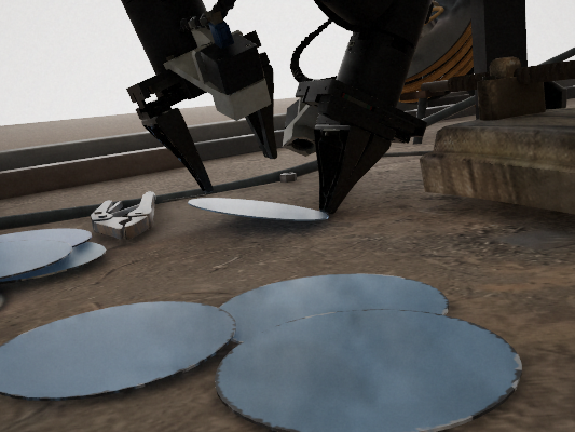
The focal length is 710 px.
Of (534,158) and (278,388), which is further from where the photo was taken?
(534,158)

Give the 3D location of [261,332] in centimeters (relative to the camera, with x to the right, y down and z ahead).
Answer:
(-1.2, 5.4, 33.4)

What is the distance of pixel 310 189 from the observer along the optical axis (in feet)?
2.512

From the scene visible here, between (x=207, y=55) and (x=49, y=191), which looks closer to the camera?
(x=207, y=55)

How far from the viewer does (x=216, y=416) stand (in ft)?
0.845

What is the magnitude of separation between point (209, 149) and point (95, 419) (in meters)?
0.935

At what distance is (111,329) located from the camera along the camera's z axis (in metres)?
0.354

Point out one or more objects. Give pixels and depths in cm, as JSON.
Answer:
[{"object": "grey locking pliers", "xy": [134, 224], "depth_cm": 58.3}, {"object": "light blue round metal disc", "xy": [284, 211], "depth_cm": 59.6}, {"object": "long metal tube", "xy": [51, 176], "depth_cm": 96.1}]

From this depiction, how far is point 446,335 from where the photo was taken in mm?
304

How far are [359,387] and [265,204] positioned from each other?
0.376 meters

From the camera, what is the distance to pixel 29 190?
3.094 ft

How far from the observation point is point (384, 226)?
0.549 metres

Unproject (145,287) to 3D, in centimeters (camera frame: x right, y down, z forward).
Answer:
(-8.8, 4.4, 43.8)

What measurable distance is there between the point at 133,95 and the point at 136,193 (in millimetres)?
318

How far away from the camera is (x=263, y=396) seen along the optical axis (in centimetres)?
26.3

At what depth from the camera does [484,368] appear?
0.885 ft

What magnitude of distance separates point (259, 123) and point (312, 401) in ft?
1.210
